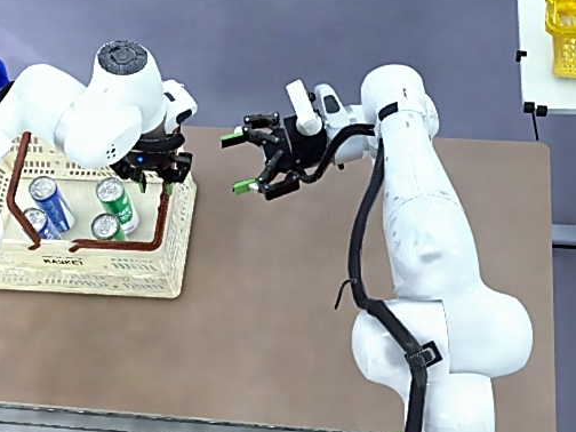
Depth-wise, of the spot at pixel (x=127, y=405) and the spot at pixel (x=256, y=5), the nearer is the spot at pixel (x=127, y=405).
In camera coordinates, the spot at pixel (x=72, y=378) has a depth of 1.74 meters.
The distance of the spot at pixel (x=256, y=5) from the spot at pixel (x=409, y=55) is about 0.56 meters.
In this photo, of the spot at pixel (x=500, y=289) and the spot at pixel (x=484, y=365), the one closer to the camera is the spot at pixel (x=484, y=365).
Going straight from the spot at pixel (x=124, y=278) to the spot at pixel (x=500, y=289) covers 0.68 meters.
